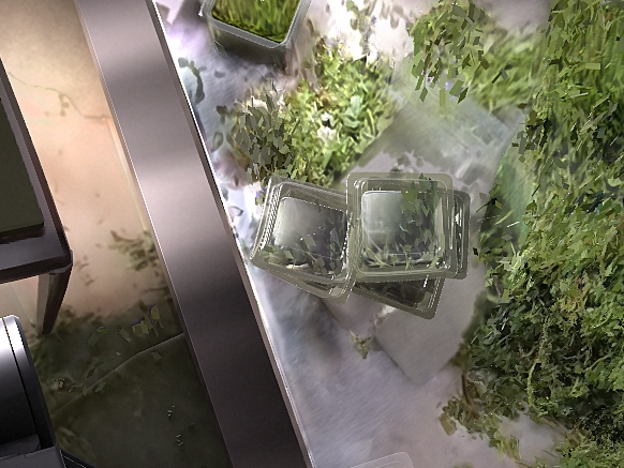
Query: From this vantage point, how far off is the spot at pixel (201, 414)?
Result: 2.74 m
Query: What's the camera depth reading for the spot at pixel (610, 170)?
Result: 2.16 m
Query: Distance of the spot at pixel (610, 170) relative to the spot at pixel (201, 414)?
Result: 0.88 m
